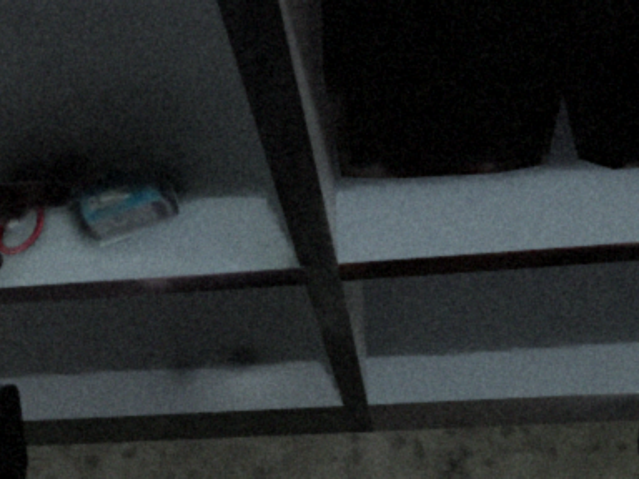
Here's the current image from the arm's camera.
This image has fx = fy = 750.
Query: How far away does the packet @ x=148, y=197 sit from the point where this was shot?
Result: 53.0 cm
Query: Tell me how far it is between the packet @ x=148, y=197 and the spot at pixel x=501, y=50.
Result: 25.9 cm
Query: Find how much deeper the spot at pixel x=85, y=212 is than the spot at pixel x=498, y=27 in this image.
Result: 8.0 cm
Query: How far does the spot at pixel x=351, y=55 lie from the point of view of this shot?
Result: 45.5 cm
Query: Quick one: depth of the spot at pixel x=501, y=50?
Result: 44.1 cm
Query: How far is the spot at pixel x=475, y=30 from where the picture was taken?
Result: 45.2 cm
